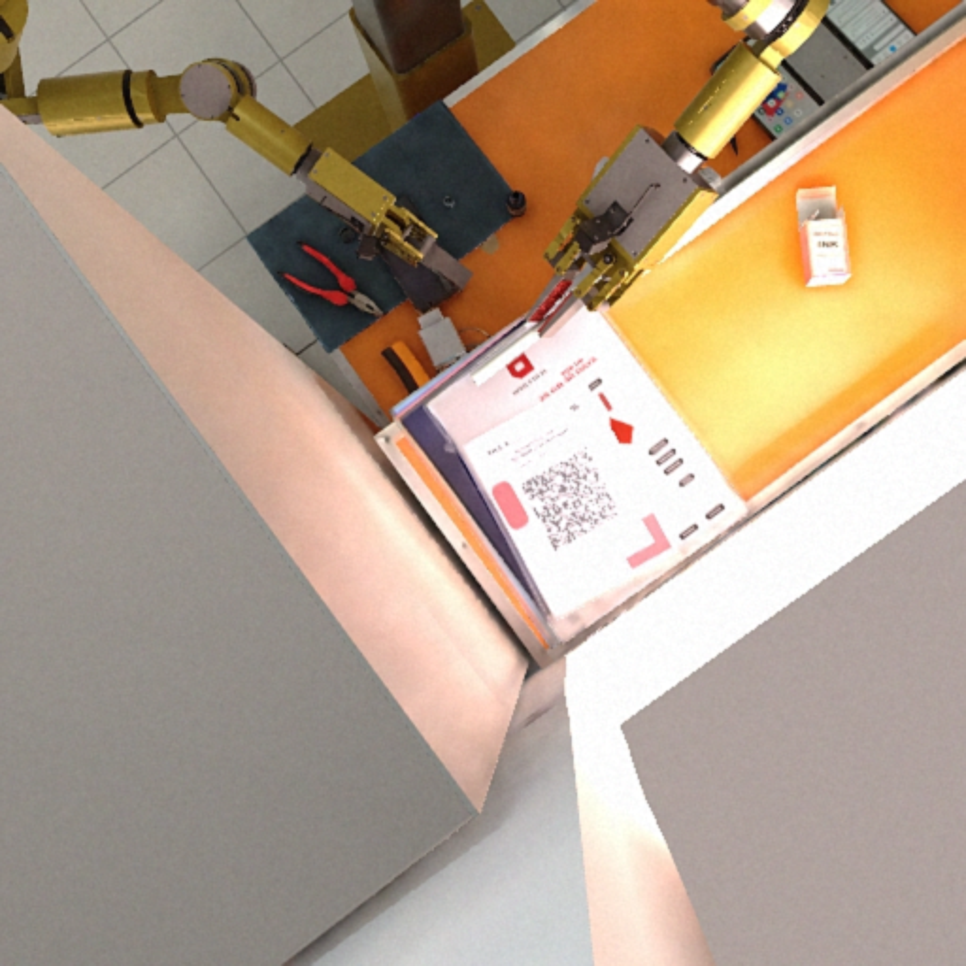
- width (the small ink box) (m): 0.046
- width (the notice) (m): 0.146
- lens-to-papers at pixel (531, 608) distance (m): 1.076
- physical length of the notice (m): 0.207
